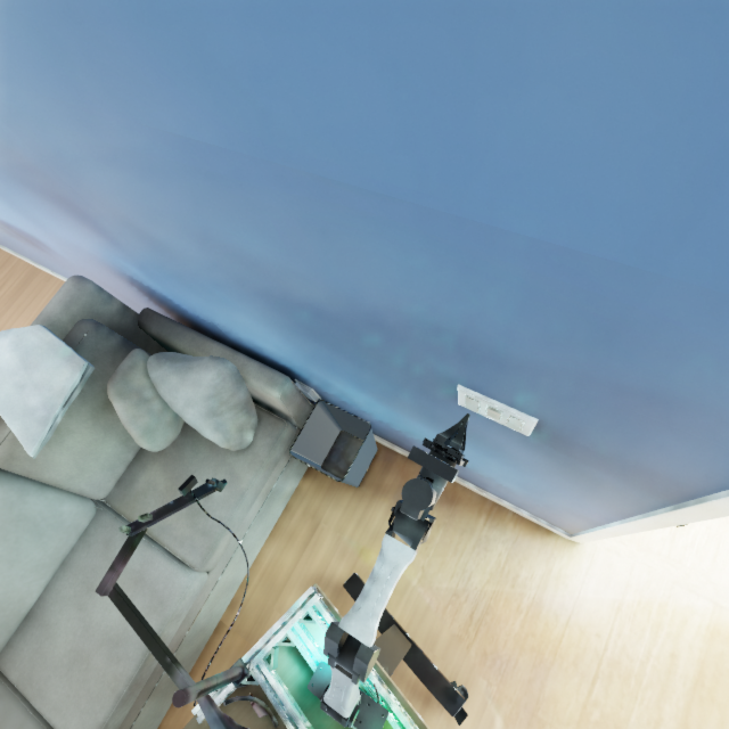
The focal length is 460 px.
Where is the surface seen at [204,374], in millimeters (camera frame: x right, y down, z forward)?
(-562, 34, 1616)

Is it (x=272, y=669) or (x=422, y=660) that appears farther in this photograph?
(x=422, y=660)

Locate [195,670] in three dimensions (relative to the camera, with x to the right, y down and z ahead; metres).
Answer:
(-0.707, 1.278, 1.925)

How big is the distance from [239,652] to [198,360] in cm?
124.5

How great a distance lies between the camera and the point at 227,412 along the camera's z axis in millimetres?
1666

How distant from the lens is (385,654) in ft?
4.367

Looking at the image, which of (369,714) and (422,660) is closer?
(369,714)

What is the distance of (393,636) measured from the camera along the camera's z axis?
1.573m

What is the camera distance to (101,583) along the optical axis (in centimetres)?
108.4

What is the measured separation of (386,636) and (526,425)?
3.297 feet

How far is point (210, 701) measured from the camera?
3.475 ft

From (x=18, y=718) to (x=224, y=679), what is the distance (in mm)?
1024

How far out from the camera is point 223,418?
1.658 meters

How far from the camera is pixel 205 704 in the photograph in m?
1.050

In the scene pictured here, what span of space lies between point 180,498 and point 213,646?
4.050 feet

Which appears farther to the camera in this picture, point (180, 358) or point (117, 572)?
point (180, 358)

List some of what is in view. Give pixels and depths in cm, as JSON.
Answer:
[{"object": "sofa pillow", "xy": [214, 404], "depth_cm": 163.4}, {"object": "wall light switch", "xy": [527, 428], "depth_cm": 91.3}, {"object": "dark grey container", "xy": [326, 436], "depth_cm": 209.1}]

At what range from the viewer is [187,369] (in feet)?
5.349
